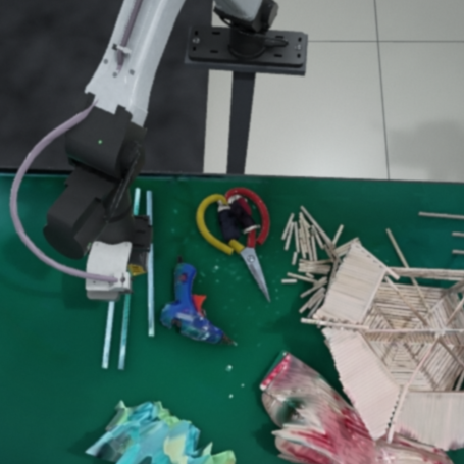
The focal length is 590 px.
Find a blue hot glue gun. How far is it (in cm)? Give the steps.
Pixel: (187, 318)
Edge pixels: (163, 324), (201, 303)
Size in pixels = √((201 - 163)² + (324 - 303)²) = 43 px
Real size ≈ 6.6 cm
Distance = focal length × real size / size in pixels = 590 × 6.6 / 43 = 90.6 cm
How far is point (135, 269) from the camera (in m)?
0.856
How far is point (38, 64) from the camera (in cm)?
197.2
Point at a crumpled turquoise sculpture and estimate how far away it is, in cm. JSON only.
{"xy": [163, 455], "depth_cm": 76.8}
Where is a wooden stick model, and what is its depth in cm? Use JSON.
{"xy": [373, 385], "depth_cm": 73.8}
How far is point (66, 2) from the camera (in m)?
2.050
